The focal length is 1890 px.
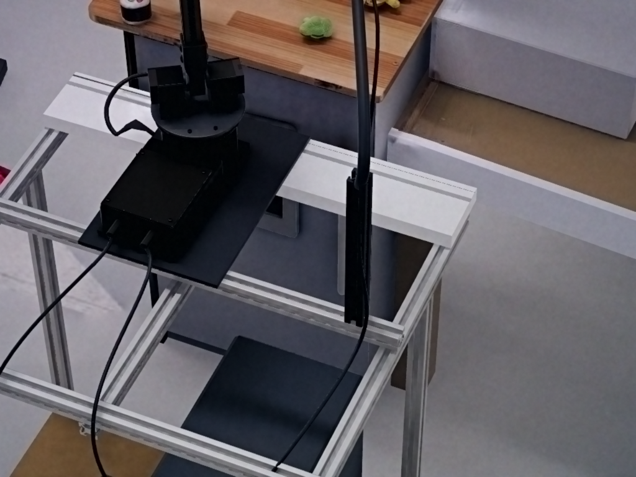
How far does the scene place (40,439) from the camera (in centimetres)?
243.2

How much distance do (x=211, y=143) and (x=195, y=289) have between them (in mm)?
621

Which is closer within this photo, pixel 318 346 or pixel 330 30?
pixel 330 30

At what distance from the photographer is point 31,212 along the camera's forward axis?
206.7 centimetres

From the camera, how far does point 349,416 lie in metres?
1.897

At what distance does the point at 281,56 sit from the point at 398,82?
15.5 cm

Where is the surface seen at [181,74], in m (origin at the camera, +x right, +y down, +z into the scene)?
(-0.146, -0.176, 2.026)

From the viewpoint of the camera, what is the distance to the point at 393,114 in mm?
2342

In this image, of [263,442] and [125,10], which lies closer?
[263,442]

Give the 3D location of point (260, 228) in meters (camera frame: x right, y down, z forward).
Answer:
(-0.076, -0.013, 2.498)

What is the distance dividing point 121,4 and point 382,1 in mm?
318

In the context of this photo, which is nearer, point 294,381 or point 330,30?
point 294,381

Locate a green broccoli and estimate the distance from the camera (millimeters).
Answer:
(310, 27), 2269 millimeters

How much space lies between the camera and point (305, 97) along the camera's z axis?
2.295 meters

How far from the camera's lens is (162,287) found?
8.773 feet

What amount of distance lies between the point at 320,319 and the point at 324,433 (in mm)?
152

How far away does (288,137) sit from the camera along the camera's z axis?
214.0 cm

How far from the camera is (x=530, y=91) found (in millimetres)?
2359
